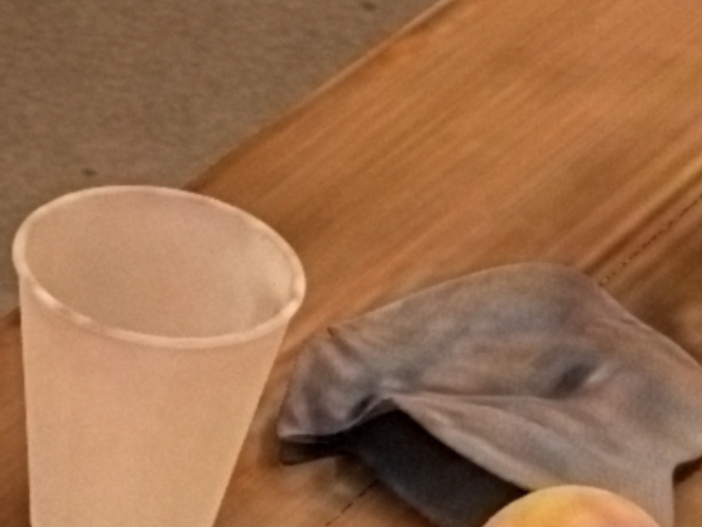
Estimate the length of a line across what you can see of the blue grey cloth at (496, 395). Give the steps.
Physical size ~ 12.9 cm
Edges: (332, 325), (679, 474)
Apparent size = sqrt((679 - 332)**2 + (474 - 325)**2) = 378 px
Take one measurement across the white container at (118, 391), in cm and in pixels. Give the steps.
Physical size ~ 7.4 cm
Edges: (24, 391), (267, 375)
Apparent size = sqrt((267 - 24)**2 + (391 - 375)**2) = 244 px
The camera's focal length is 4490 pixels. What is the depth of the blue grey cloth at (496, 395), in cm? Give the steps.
Distance = focal length * physical size / apparent size = 4490 * 12.9 / 378 = 153.2 cm
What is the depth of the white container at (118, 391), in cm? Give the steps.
Distance = focal length * physical size / apparent size = 4490 * 7.4 / 244 = 136.2 cm
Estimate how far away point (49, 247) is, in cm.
136.6
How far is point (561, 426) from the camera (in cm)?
146.7
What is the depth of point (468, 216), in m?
1.603
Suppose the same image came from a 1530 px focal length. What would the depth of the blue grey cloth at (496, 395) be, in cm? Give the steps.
Distance = focal length * physical size / apparent size = 1530 * 12.9 / 378 = 52.2 cm
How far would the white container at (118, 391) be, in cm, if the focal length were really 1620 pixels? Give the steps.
Distance = focal length * physical size / apparent size = 1620 * 7.4 / 244 = 49.1 cm
